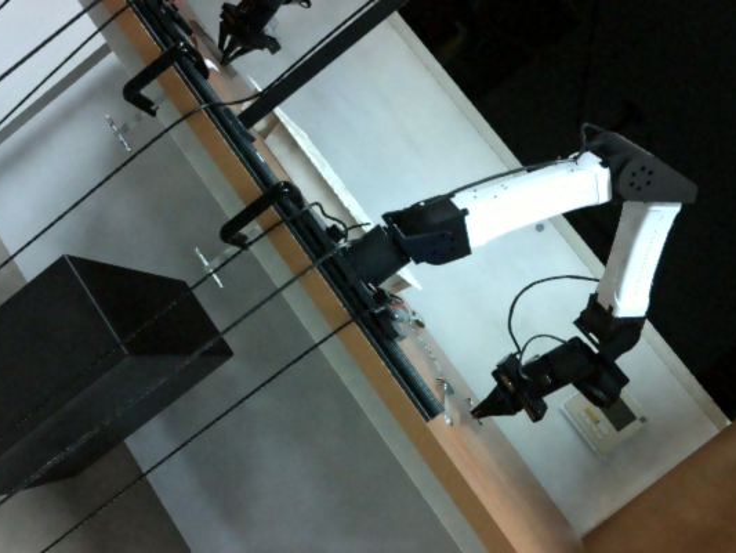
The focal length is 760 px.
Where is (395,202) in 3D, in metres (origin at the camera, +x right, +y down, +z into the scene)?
(0.063, -0.169, 1.744)

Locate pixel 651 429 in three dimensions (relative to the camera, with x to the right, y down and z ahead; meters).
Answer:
(0.587, 0.316, 1.573)

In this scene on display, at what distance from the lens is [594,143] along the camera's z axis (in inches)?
38.68

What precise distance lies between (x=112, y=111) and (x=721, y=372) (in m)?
1.558

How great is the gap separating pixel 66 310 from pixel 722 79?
4.677 feet

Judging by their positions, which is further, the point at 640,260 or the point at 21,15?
the point at 21,15

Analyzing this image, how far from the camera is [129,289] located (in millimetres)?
1280

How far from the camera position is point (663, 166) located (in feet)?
3.093

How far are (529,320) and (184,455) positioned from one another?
85.4 cm

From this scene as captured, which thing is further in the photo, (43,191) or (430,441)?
(43,191)

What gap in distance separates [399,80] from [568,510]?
102.3 centimetres

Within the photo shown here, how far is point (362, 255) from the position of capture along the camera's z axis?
919 millimetres

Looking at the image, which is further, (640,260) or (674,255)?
(674,255)

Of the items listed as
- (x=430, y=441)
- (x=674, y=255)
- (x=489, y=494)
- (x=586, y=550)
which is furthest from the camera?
(x=674, y=255)

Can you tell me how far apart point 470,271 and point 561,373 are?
0.607m

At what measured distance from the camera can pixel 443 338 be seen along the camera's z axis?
5.530 feet

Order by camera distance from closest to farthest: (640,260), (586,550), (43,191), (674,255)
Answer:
(640,260) < (586,550) < (674,255) < (43,191)

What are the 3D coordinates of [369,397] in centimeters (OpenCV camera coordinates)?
(0.2, 15.6, 98.3)

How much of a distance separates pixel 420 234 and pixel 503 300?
79.7 cm

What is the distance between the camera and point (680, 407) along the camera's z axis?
1.566 meters

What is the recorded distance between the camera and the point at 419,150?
1.746m

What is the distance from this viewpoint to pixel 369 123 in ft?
5.836

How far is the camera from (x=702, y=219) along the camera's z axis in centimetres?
164.8
